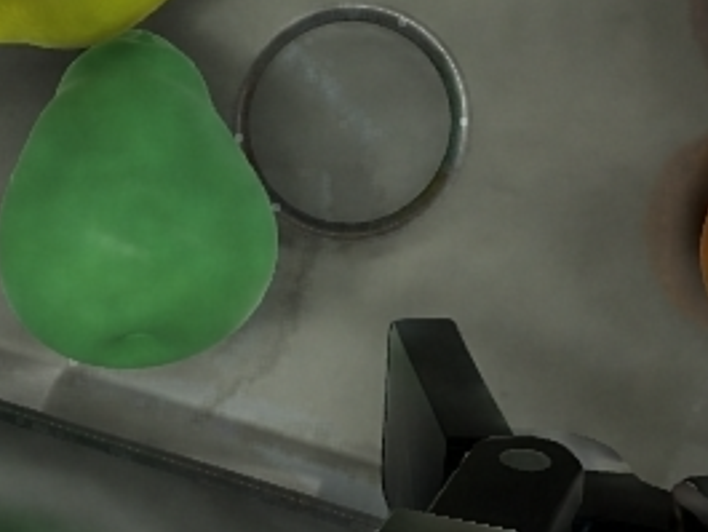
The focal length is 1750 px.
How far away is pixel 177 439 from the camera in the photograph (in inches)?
12.81

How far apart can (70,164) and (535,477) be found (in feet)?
0.444

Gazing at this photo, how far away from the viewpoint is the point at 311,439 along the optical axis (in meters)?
0.328

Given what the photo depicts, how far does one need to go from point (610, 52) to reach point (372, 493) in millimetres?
92

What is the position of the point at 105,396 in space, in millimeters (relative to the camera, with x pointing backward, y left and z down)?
(-323, 46, 24)

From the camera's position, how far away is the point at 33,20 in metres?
0.283

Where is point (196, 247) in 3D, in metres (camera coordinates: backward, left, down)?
(-0.275, 0.025, -0.003)

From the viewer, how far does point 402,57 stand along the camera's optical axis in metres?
0.322

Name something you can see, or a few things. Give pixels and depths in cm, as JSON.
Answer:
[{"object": "green pear", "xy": [116, 159], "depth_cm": 27.4}]

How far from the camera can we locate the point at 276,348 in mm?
325

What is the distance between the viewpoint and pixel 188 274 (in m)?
0.275

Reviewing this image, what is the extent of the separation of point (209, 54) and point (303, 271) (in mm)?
43

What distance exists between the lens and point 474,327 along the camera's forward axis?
1.077 feet

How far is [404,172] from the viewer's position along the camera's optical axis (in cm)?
32.5
